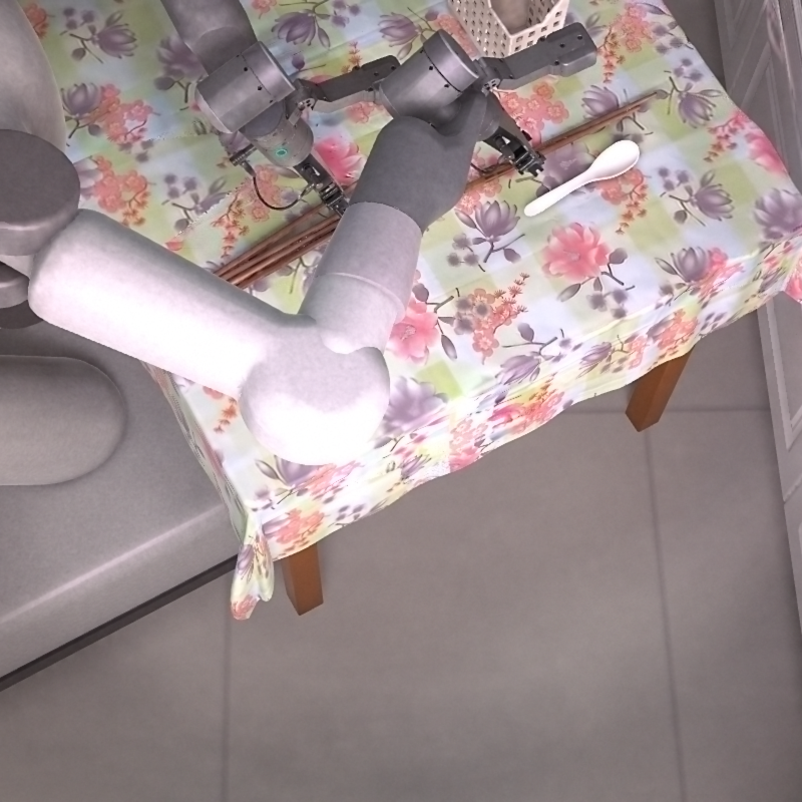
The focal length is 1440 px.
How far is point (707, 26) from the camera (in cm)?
282.0
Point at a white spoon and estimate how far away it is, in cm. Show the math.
Position in the image: (622, 159)
Opposite edges: (533, 215), (637, 145)
Span in pixels = √((637 − 533)² + (215 − 145)²) = 125 px
True span ≈ 16.0 cm
Distance = focal length × true span / span in pixels = 1440 × 16.0 / 125 = 184.3 cm
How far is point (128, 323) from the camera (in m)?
1.180
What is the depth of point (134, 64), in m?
1.769
